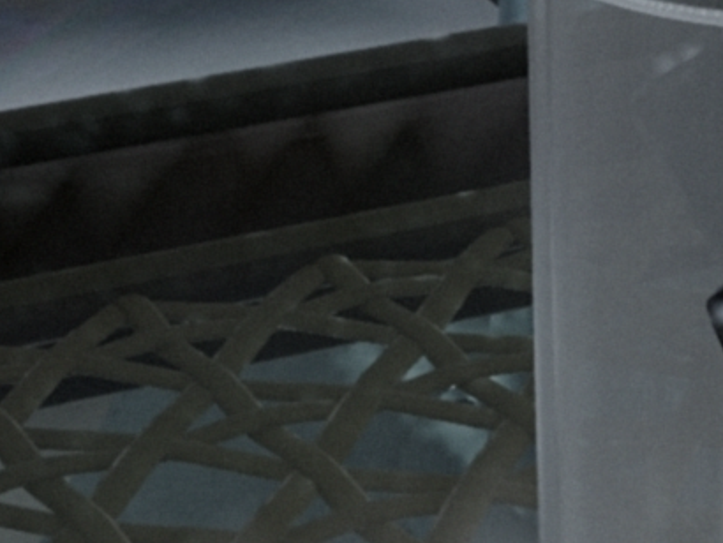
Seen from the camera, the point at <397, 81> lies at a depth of 635 millimeters.
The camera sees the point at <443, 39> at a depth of 643 millimeters.
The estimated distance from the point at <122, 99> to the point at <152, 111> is 7 millimeters.
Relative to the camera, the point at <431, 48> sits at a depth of 640 millimeters.
